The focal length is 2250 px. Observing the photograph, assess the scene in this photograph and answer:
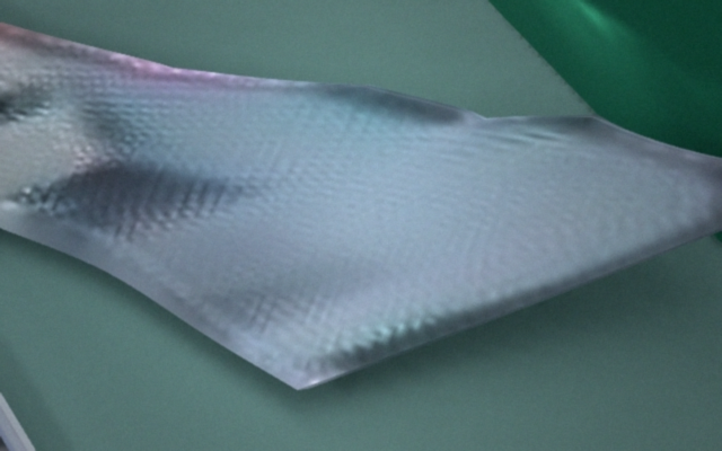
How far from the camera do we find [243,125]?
66.4cm

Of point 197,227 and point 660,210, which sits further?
point 197,227

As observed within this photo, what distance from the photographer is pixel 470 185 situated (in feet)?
2.057

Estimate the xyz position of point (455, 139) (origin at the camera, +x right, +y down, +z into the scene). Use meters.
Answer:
(0.027, -0.025, 0.640)

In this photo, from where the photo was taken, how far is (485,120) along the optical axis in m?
0.641

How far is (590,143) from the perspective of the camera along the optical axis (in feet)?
2.029

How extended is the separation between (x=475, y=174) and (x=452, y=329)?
0.046 meters

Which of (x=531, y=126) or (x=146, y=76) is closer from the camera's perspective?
(x=531, y=126)

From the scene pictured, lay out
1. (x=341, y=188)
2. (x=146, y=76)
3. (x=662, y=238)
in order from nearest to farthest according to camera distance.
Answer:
(x=662, y=238) → (x=341, y=188) → (x=146, y=76)

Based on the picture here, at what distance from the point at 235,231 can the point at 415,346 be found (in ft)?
0.228

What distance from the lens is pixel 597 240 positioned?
1.988 ft

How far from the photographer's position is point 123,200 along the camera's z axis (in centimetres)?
66.6

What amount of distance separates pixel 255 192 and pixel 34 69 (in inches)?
3.71

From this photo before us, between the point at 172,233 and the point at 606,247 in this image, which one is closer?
the point at 606,247

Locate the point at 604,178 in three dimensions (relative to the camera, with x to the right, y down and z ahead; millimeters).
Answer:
(66, -13, 611)

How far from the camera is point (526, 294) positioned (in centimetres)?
60.9

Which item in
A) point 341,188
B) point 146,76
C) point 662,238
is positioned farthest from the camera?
point 146,76

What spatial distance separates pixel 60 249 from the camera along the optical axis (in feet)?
2.190

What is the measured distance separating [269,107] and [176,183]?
0.115ft

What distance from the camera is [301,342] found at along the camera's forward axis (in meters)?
0.627

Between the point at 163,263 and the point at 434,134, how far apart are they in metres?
0.087

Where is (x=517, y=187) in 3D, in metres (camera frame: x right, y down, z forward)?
(0.043, -0.010, 0.620)
